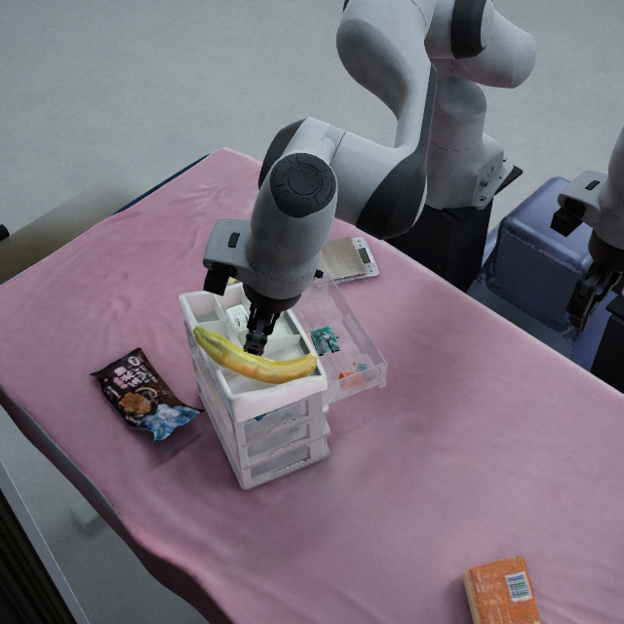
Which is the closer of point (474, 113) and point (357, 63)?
point (357, 63)

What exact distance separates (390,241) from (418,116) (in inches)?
56.01

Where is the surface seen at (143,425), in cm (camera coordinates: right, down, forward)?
(-27.1, 18.3, 144.6)

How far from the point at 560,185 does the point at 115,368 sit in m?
0.955

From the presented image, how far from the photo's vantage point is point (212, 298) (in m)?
1.365

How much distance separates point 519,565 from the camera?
1.257 metres

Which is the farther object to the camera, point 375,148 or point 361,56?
point 361,56

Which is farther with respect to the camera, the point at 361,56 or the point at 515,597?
the point at 515,597

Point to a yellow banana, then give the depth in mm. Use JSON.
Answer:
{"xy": [244, 362], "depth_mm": 1249}

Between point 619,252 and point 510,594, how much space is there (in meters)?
0.490

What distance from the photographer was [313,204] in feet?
3.000

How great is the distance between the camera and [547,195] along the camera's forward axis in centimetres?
180.3

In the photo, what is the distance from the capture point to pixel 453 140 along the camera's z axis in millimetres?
1687

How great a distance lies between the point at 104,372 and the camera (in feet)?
5.035

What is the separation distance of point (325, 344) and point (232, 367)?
19.2cm

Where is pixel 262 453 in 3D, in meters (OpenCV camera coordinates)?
(-0.075, 0.216, 1.363)

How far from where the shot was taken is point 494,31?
1.484m

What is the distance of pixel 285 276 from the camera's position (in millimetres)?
1005
